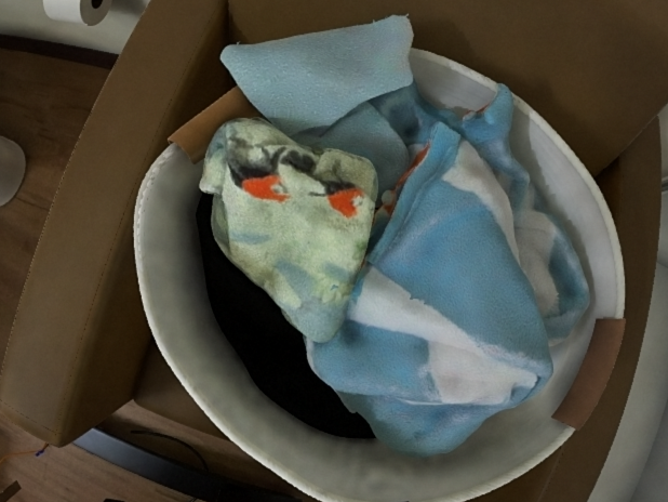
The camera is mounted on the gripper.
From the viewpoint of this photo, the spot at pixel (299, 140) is 347 mm away.
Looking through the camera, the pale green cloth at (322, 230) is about 302 mm away.
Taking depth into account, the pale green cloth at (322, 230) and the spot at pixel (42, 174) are 1155 mm apart.
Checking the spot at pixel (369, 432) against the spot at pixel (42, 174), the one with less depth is the spot at pixel (369, 432).
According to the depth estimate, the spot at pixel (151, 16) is 399 mm from the camera.
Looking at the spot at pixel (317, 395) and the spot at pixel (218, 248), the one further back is the spot at pixel (317, 395).
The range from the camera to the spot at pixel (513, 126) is 382 mm.
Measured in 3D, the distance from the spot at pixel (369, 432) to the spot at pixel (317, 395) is 75 mm.
